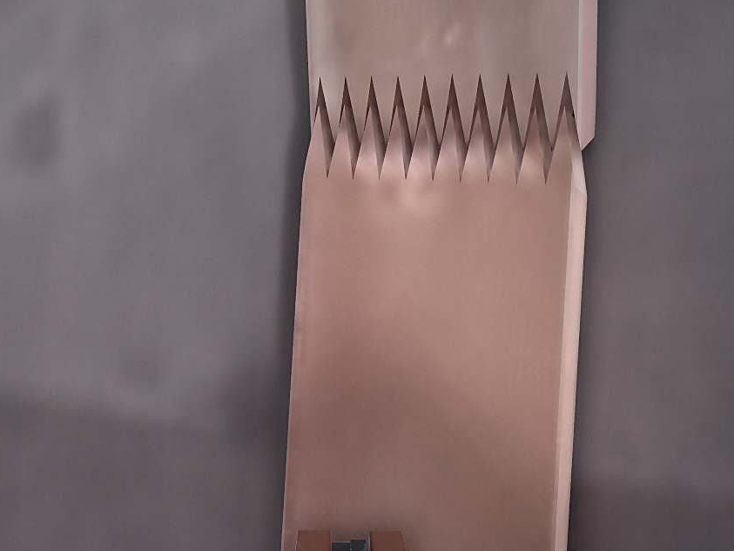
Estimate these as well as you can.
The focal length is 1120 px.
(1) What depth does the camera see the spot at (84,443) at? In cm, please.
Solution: The camera is 19.2 centimeters from the spot at (84,443).
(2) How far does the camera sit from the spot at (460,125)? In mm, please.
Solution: The spot at (460,125) sits about 163 millimeters away.
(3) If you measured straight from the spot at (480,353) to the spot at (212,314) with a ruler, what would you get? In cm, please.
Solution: ~5.1 centimeters
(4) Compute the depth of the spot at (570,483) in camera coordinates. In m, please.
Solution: Around 0.169 meters.
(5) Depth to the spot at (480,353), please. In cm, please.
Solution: Close to 15.7 centimeters.
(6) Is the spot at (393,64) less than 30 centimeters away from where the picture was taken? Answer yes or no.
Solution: yes
